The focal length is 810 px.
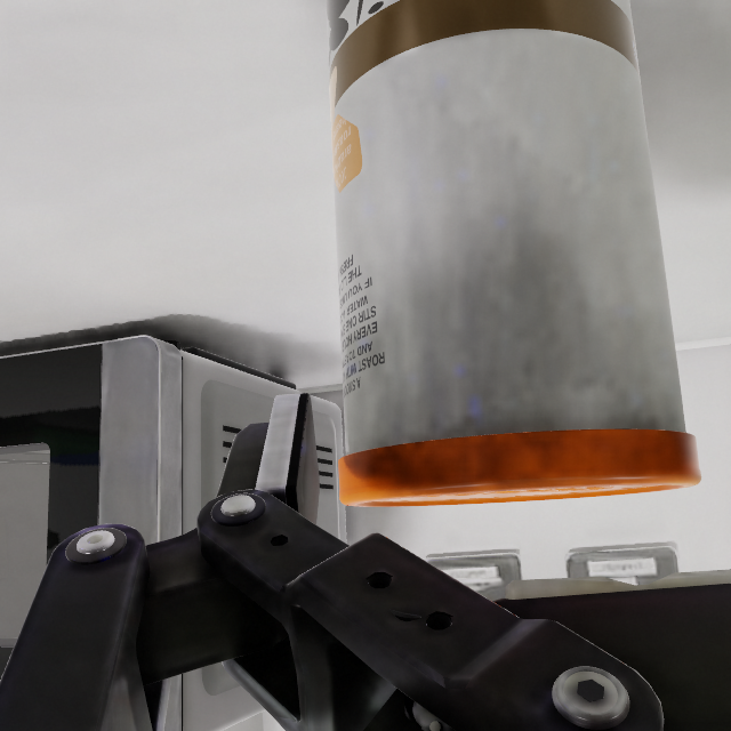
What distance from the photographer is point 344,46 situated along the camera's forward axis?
178 mm

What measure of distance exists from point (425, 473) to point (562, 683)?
7.7 centimetres

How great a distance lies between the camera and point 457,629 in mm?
80

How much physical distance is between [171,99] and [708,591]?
0.225m

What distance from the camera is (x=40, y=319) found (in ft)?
1.634

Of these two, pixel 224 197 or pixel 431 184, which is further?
pixel 224 197

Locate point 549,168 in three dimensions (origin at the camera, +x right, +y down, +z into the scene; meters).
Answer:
(0.035, -0.037, 0.152)

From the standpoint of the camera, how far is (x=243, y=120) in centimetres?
27.4

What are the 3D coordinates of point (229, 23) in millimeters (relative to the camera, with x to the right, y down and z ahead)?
(-38, -94, 222)

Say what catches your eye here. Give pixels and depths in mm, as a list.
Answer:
- orange lid [482, 476]: 140 mm

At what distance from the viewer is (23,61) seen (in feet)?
0.769

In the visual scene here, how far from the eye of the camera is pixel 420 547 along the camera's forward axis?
0.711 m

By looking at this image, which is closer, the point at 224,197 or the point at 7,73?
the point at 7,73

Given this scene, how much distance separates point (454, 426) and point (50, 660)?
0.079m

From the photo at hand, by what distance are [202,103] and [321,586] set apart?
0.211 meters

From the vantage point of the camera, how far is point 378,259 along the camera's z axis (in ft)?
0.528

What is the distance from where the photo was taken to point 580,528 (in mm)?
665

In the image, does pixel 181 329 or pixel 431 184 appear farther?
pixel 181 329
